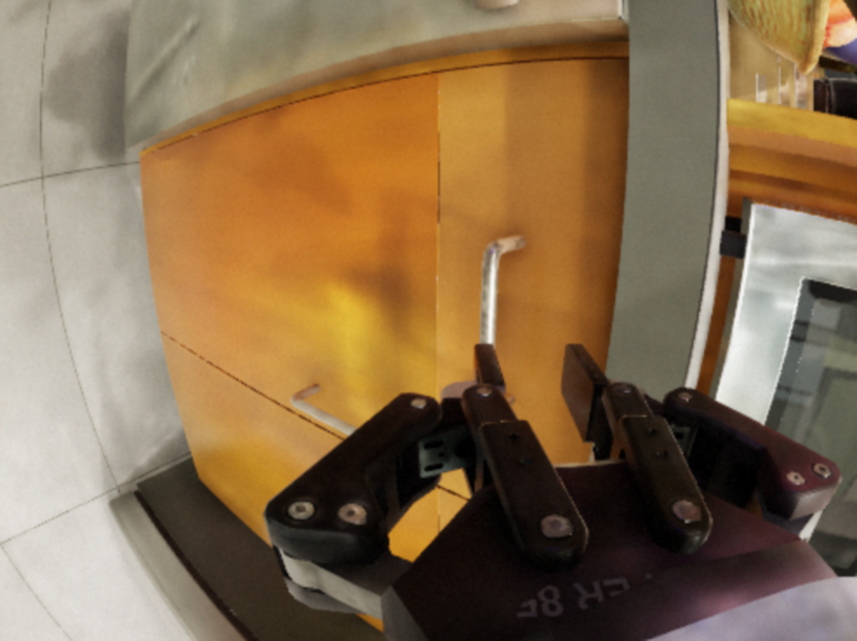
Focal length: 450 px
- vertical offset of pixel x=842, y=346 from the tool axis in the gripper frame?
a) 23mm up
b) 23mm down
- b
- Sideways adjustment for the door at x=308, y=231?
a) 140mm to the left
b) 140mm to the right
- a
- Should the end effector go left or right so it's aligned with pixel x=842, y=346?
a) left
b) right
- b
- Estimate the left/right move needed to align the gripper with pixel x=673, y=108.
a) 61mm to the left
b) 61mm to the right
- b
